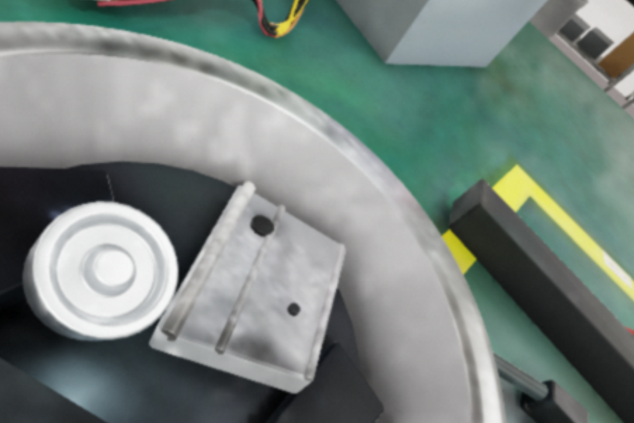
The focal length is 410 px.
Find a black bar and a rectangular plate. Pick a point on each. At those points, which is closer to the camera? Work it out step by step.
Black bar: at (596, 356), depth ≈ 18.9 cm
Rectangular plate: at (227, 295), depth ≈ 9.6 cm
Compare the depths: 9.6 < 18.9
Closer: rectangular plate
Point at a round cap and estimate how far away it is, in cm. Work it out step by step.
Position in the image: (92, 297)
Edge pixels: (100, 202), (100, 339)
Apparent size = 339 − 202 = 137 px
Physical size ≈ 2.7 cm
Depth = focal length × physical size ÷ apparent size = 410 × 2.7 ÷ 137 = 8.1 cm
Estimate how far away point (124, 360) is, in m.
0.093
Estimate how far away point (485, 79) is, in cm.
35.3
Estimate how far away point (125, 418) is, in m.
0.087
